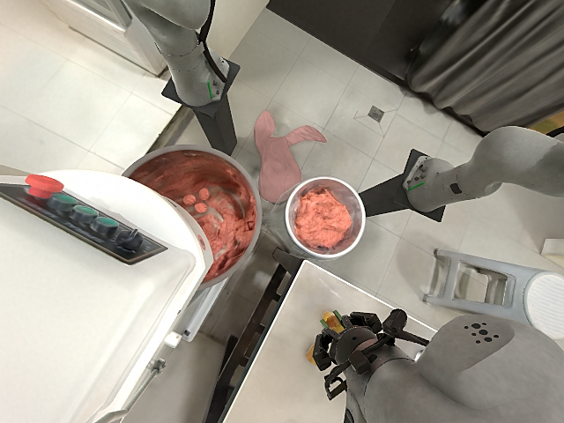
the pink ground meat seen at <323, 216> vs pixel <449, 356>, which is further away
Format: JSON Answer: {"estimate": "pink ground meat seen at <323, 216>"}
Please compare pixel <70, 394> and the green button seen at <109, 227> and say which is nearer to the camera. Format: JSON Answer: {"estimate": "pixel <70, 394>"}
How far into the scene is the pink cloth seen at <275, 173>, counting from the camera, in centimetres? Format: JSON Answer: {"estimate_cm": 133.7}
Of pixel <25, 281> and pixel <83, 221>, which has the smaller depth? Format: JSON Answer: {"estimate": "pixel <25, 281>"}
